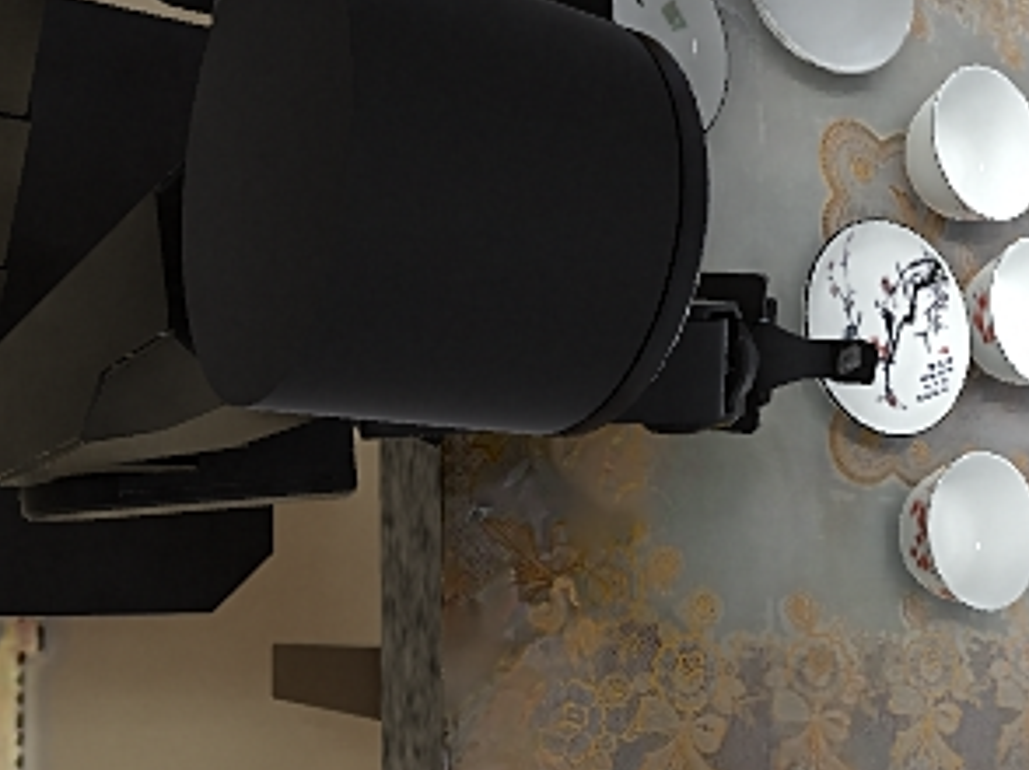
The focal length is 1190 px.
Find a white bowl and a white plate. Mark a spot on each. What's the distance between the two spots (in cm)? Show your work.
White bowl: at (1013, 327), depth: about 109.0 cm
White plate: at (866, 267), depth: about 100.4 cm
Difference in the image plane: about 15.6 cm
Depth difference = 109.0 - 100.4 = 8.6 cm
Total distance = sqrt(difference in the image plane^2 + depth difference^2) = sqrt(15.6^2 + 8.6^2) = 17.8 cm
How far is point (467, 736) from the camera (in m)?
0.808
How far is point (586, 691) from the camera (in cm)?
85.6
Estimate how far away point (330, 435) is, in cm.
60.5
